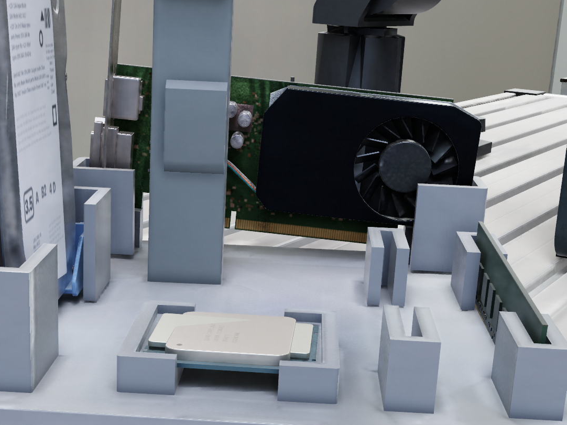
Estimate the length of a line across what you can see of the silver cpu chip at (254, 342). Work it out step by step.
True size ≈ 5.2 cm
Endpoints: (149, 336), (316, 347)
Size in pixels = sqrt((316 - 149)^2 + (347 - 336)^2) = 167 px
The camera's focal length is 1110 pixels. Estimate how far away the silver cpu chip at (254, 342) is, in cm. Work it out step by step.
Depth = focal length * true size / size in pixels = 1110 * 5.2 / 167 = 34.6 cm
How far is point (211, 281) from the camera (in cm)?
44.8
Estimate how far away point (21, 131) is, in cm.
33.9
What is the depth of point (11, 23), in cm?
32.6
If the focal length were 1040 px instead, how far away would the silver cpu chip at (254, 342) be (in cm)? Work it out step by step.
Depth = focal length * true size / size in pixels = 1040 * 5.2 / 167 = 32.4 cm
